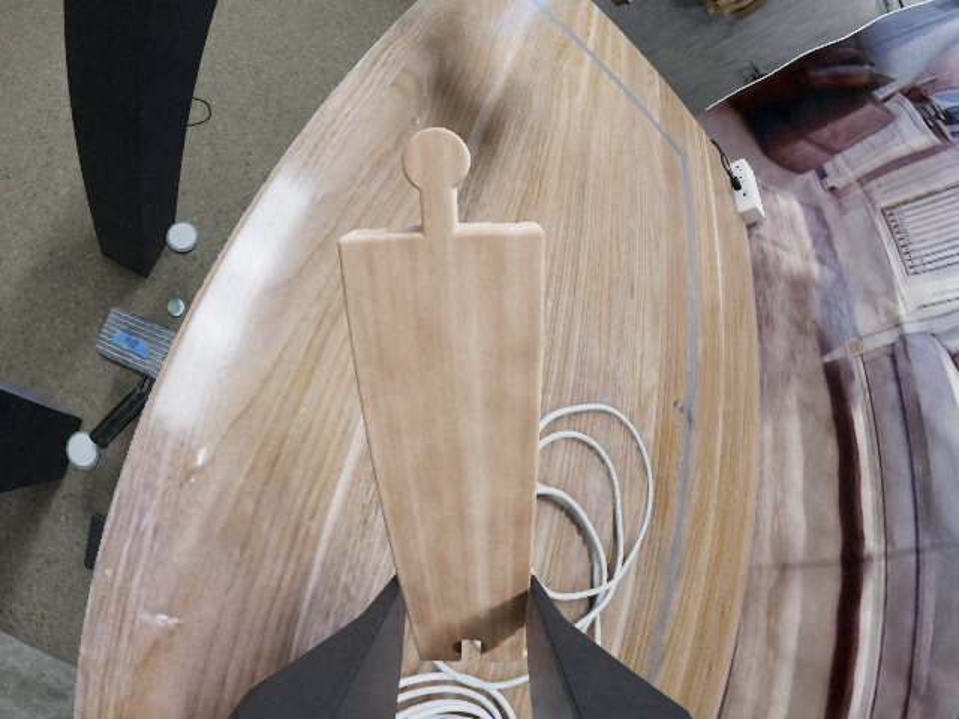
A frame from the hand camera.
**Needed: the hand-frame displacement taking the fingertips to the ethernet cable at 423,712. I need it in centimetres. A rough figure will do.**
3 left / 13 down / 8 forward

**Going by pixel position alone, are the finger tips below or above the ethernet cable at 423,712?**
above

